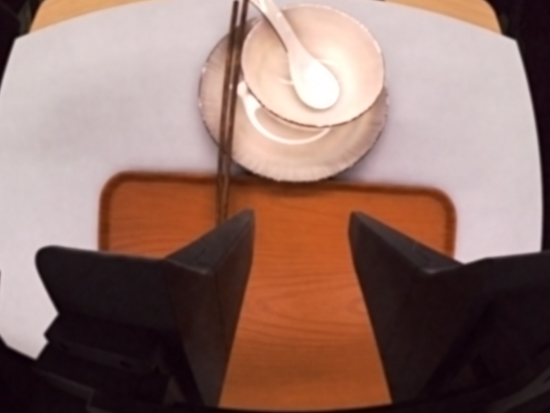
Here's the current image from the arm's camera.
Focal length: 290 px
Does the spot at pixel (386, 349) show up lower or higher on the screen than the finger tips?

Lower

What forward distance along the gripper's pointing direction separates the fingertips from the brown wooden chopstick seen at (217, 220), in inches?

4.3 inches

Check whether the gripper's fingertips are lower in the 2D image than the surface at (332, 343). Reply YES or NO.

NO

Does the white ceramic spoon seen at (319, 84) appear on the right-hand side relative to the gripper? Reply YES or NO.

YES

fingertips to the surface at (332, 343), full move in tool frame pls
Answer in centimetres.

4.4 centimetres right, 18.9 centimetres down and 8.5 centimetres forward

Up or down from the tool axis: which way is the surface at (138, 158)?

Down

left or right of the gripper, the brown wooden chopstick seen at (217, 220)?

Left

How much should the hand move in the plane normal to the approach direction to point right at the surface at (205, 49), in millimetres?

91 millimetres left and 91 millimetres up

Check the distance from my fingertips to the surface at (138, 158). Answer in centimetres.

22.9 centimetres

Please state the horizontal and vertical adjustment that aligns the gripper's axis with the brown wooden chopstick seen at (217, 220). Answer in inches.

2.4 inches left and 2.3 inches down

